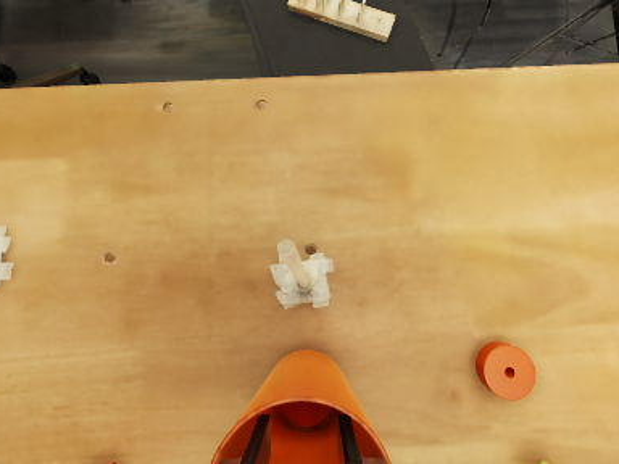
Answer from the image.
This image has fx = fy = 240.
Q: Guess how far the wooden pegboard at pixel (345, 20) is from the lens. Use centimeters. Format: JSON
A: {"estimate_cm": 48.1}
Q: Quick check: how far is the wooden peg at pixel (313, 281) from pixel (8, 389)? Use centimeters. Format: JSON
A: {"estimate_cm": 23.9}
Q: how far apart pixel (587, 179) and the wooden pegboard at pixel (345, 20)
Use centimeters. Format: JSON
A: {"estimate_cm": 50.6}
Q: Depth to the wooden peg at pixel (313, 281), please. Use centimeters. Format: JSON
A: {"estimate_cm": 18.3}
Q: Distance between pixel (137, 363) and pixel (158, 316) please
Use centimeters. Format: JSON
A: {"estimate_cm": 3.6}
